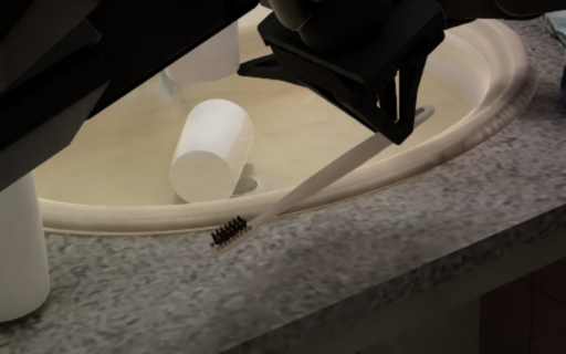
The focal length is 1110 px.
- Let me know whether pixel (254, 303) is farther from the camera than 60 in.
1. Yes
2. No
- 2.
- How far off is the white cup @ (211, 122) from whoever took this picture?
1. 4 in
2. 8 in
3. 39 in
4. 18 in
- 3.
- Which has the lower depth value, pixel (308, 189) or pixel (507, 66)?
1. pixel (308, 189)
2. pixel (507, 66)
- 1.
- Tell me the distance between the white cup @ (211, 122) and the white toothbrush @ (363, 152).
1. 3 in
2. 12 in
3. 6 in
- 2.
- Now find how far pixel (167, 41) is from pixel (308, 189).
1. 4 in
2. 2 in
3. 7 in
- 3.
